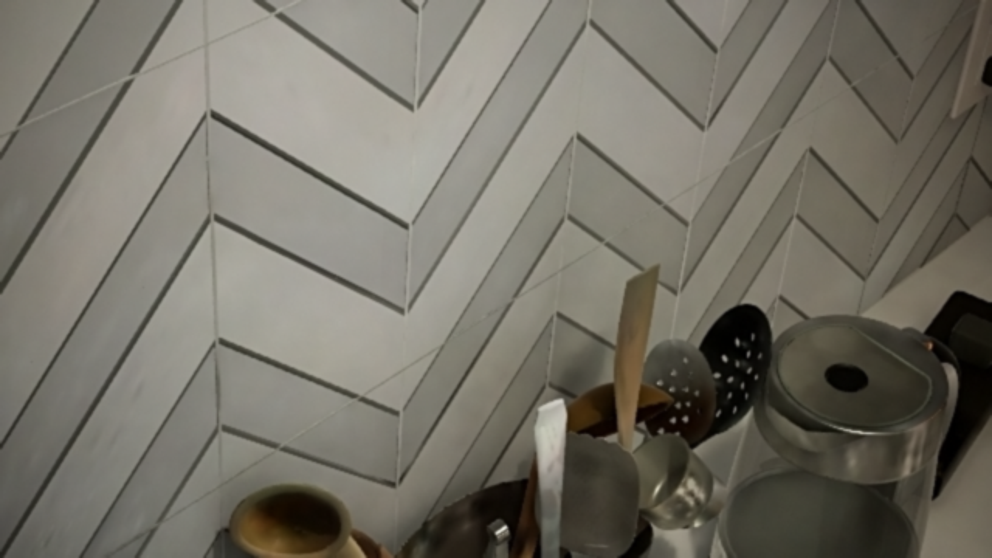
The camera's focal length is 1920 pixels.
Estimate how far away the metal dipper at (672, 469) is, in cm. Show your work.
True span ≈ 6.6 cm
Edge pixels: (669, 432), (679, 528)
Apparent span = √((679 − 669)² + (528 − 432)²) = 97 px
Depth = focal length × true span / apparent span = 1920 × 6.6 / 97 = 130.6 cm
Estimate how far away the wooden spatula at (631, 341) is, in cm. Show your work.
True span ≈ 10.9 cm
Edge pixels: (618, 430), (643, 271)
Apparent span = √((643 − 618)² + (430 − 271)²) = 161 px
Depth = focal length × true span / apparent span = 1920 × 10.9 / 161 = 130.0 cm
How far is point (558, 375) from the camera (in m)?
1.37
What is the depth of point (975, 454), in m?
1.61
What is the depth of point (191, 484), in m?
1.10
